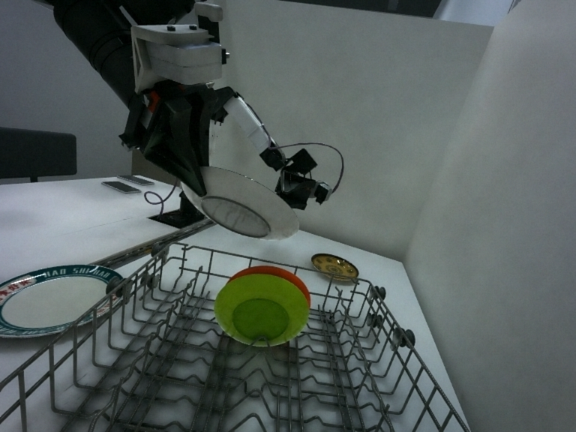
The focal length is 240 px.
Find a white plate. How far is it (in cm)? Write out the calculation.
Location: (234, 207)
Endpoints: (205, 187), (296, 232)
Size in the image = √((296 − 205)² + (232 − 187)²) = 102 px
True size ≈ 13.9 cm
Depth = focal length × true size ÷ size in the image = 240 × 13.9 ÷ 102 = 32.7 cm
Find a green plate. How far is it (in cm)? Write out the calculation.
Location: (257, 303)
Endpoints: (213, 306), (308, 312)
Size in the image = √((308 − 213)² + (312 − 306)²) = 95 px
True size ≈ 14.9 cm
Depth = focal length × true size ÷ size in the image = 240 × 14.9 ÷ 95 = 37.6 cm
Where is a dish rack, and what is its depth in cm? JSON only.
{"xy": [398, 340], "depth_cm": 39.0}
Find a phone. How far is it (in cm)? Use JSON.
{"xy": [120, 185], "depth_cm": 101.0}
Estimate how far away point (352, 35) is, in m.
0.863
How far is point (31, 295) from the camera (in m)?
0.401
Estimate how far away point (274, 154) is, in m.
0.729
